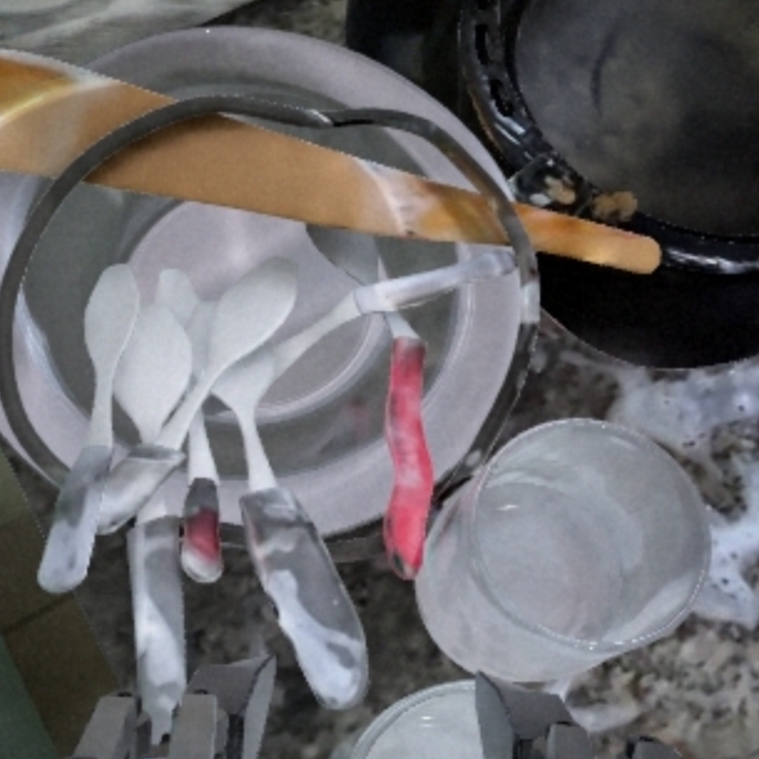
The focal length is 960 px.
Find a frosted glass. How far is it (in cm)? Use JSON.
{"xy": [553, 508], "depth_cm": 34.4}
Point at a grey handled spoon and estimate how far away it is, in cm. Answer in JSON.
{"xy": [334, 660], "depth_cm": 31.1}
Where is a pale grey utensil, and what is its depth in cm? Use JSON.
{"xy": [115, 312], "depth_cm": 38.4}
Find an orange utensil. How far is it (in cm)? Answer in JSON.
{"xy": [267, 180], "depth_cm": 38.3}
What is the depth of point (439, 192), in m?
0.386
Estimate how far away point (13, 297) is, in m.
0.362
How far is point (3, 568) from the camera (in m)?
1.247
